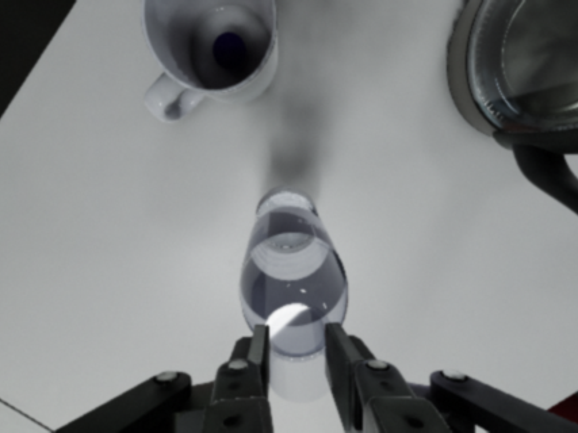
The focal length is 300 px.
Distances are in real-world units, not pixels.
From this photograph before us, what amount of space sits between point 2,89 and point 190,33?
1.122 meters

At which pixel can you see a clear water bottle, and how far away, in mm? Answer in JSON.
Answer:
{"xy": [274, 269], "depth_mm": 142}

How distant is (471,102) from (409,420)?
0.295 metres

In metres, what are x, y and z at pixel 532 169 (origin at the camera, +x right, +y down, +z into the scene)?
(0.190, -0.037, 0.240)

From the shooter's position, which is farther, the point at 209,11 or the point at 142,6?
the point at 209,11

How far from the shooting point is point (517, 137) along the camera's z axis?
255 mm

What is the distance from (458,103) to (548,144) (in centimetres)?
8.8

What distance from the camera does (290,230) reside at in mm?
170

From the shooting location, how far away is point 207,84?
0.932 ft

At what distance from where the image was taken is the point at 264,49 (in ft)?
0.909

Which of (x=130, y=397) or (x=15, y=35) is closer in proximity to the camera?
(x=130, y=397)

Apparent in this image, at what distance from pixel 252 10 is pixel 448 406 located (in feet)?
1.003

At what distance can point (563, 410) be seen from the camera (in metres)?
0.471

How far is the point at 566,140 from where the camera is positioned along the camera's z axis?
0.713 feet

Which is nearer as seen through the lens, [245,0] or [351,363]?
[351,363]

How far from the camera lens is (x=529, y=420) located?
0.208 feet

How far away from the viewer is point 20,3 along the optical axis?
0.870m

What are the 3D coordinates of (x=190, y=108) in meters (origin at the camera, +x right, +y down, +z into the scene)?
(-0.095, -0.103, 0.278)
